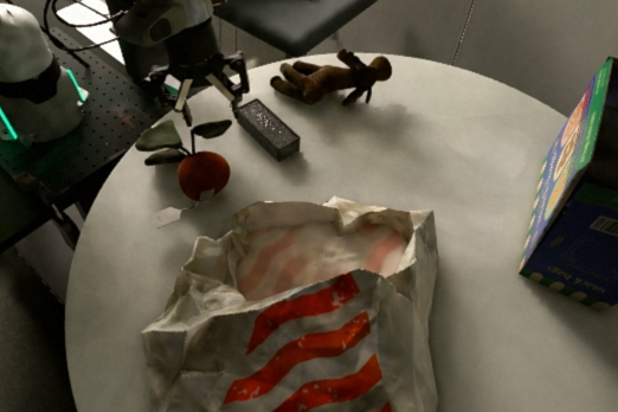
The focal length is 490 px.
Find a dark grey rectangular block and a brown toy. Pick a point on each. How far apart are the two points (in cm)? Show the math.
Dark grey rectangular block: pixel (272, 128), depth: about 83.8 cm
Brown toy: pixel (308, 79), depth: about 88.2 cm
Difference across the image: about 10.9 cm
Depth difference = 88.2 - 83.8 = 4.4 cm
Straight-line distance = sqrt(difference across the image^2 + depth difference^2) = sqrt(10.9^2 + 4.4^2) = 11.8 cm
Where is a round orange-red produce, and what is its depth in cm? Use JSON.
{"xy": [201, 186], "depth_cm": 72.7}
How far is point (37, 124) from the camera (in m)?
0.931
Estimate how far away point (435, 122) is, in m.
0.895
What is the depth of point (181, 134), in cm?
86.7
